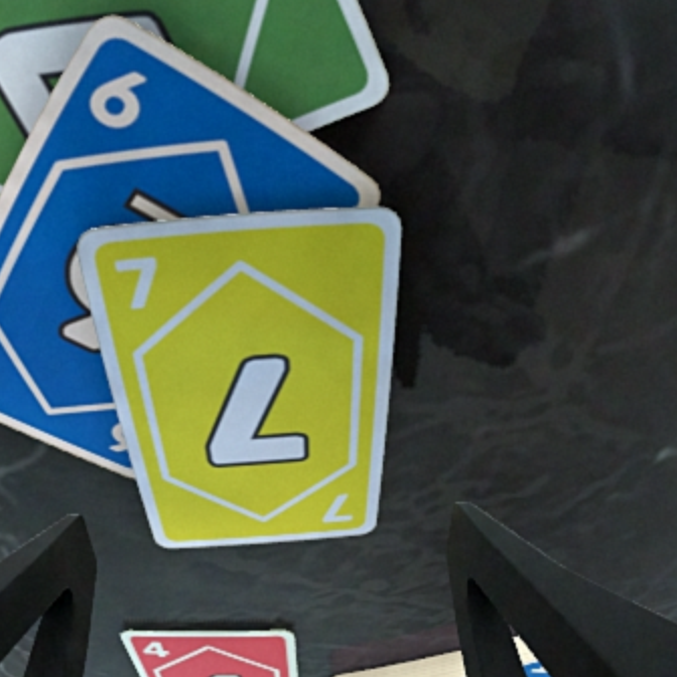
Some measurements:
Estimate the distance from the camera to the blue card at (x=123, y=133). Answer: around 9.0 centimetres
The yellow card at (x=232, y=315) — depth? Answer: around 11.0 centimetres
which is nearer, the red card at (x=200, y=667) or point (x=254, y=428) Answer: point (x=254, y=428)
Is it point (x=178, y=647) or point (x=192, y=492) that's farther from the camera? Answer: point (x=178, y=647)
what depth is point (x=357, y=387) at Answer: around 12.4 centimetres
